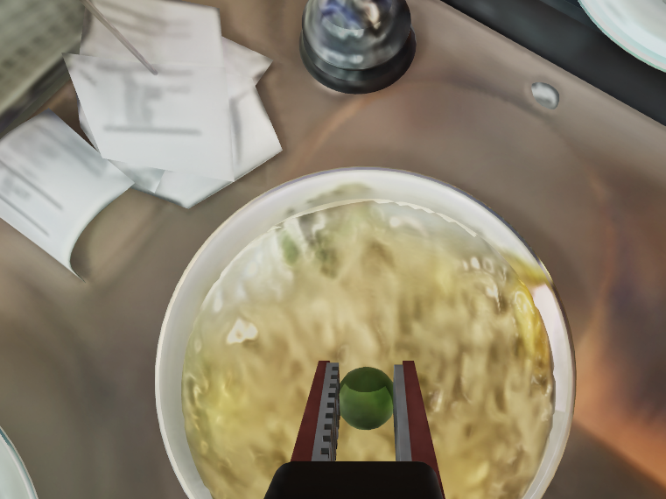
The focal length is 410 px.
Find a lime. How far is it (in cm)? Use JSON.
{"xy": [364, 398], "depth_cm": 13.5}
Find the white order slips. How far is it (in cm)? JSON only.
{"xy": [196, 86], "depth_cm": 26.7}
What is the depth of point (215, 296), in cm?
21.2
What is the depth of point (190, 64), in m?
0.274
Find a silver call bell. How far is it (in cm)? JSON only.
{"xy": [355, 54], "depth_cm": 27.3}
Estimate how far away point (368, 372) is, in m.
0.141
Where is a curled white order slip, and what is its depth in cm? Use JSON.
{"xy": [37, 157], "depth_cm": 25.6}
